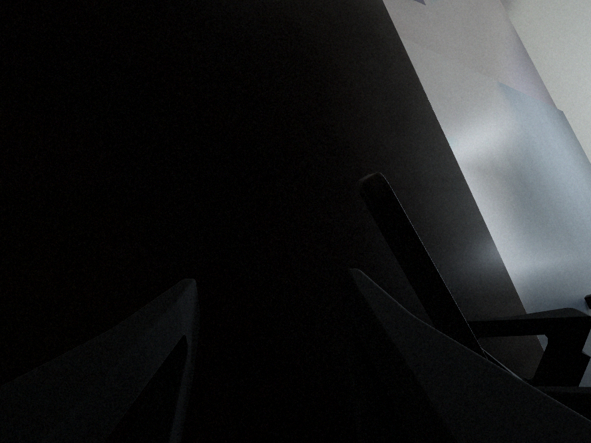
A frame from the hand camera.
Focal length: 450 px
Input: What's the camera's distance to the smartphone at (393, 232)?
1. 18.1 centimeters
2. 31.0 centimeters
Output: 1
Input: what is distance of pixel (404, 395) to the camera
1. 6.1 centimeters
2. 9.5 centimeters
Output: 1
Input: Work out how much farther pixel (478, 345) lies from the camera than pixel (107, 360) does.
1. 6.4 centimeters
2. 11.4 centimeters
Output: 2
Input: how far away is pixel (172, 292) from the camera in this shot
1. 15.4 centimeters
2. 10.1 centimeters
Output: 2
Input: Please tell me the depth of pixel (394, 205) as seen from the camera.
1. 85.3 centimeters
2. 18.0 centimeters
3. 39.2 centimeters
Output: 2
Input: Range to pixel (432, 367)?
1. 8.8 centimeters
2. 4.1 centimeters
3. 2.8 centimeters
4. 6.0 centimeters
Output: 4
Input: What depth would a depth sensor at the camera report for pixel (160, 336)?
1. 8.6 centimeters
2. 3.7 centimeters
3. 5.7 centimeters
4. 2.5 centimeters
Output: 1
